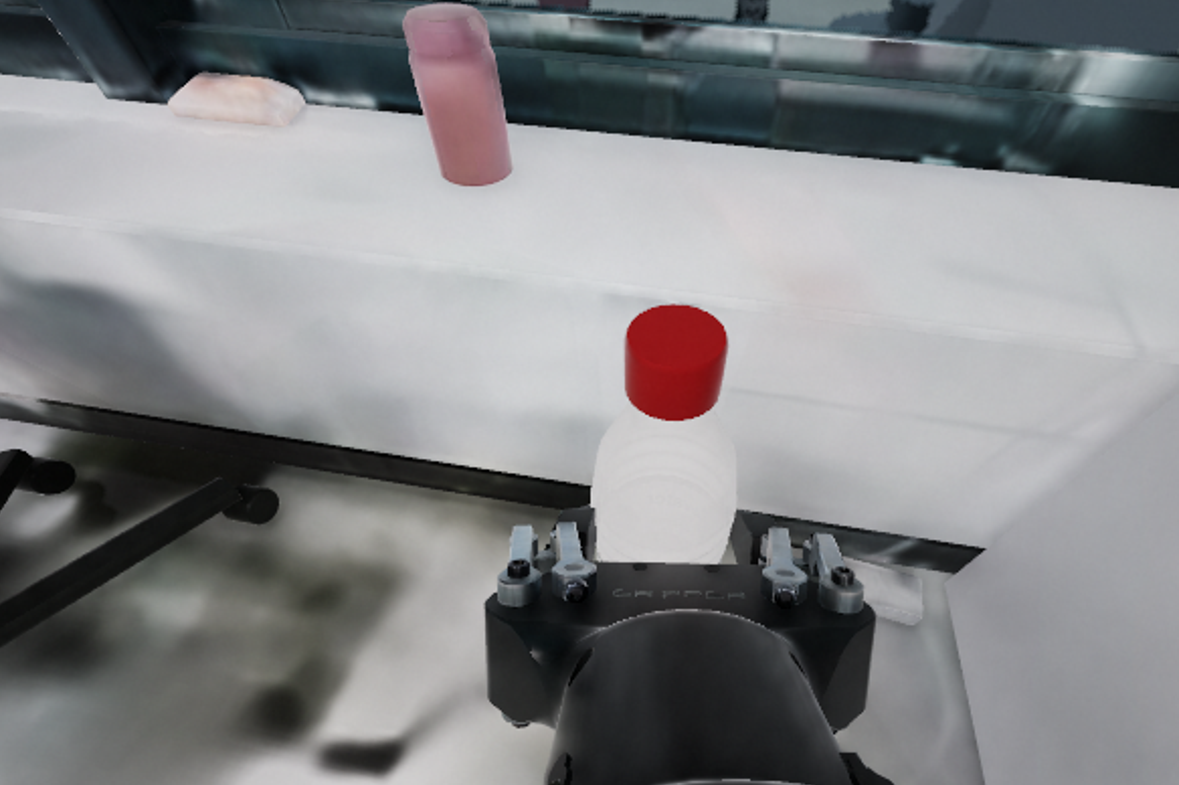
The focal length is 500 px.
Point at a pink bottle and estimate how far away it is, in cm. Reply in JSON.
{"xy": [462, 126], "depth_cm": 45.6}
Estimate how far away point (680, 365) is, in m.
0.140
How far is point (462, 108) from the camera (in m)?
0.446
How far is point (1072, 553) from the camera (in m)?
0.439
